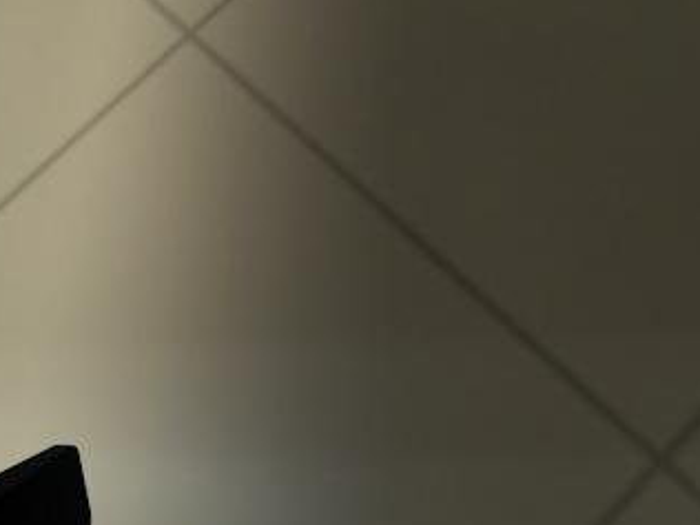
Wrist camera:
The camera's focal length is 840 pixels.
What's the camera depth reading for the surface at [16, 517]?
9.8 centimetres
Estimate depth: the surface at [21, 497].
9.9 centimetres
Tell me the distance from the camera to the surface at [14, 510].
9.8 centimetres
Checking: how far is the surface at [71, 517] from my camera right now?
11.4 centimetres
